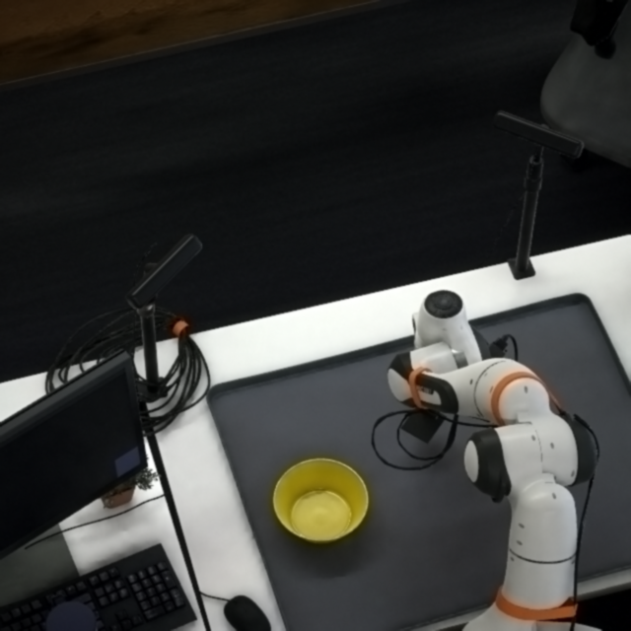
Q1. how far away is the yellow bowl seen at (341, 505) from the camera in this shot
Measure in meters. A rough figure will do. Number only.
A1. 4.4

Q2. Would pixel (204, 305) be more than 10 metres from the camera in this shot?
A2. No

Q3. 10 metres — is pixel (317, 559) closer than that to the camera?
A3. Yes

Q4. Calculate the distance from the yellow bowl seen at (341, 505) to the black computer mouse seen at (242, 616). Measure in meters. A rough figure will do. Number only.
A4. 0.3

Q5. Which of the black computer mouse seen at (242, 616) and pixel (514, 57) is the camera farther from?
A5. pixel (514, 57)

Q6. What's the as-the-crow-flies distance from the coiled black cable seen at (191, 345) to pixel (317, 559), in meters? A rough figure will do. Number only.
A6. 0.5

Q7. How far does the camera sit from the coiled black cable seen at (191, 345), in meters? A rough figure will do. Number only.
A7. 4.6

